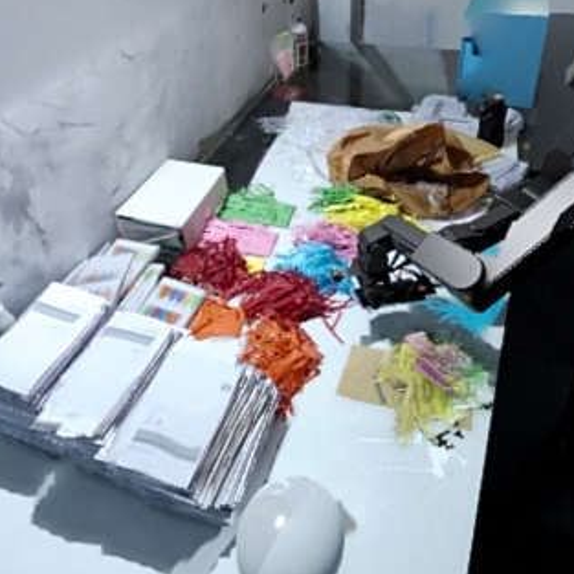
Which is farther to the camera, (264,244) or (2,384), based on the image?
(264,244)

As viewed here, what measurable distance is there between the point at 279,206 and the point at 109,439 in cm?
110.3

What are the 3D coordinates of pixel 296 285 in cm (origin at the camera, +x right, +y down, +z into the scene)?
(2.2, -0.8, 176.3)

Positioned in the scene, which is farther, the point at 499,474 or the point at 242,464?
the point at 499,474

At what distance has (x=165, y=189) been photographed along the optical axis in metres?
2.032

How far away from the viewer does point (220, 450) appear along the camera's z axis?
1311 mm

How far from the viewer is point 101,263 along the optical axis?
5.955ft

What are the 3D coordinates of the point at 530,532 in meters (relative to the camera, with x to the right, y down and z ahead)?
(0.647, 0.649, 1.916)

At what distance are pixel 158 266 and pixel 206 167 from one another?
44.7 centimetres

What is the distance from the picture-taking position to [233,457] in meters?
1.339

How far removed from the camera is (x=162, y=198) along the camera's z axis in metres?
1.992

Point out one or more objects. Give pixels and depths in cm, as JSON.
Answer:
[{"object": "smooth white dome", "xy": [303, 565], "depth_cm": 118.3}, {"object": "white box", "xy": [165, 209], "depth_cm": 194.4}]

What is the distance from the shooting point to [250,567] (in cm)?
119.4

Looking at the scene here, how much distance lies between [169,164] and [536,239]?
128.4 cm

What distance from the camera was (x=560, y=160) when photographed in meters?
1.670

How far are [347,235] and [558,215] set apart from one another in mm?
792

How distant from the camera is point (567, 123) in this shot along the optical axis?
1625mm

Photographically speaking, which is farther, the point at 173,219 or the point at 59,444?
the point at 173,219
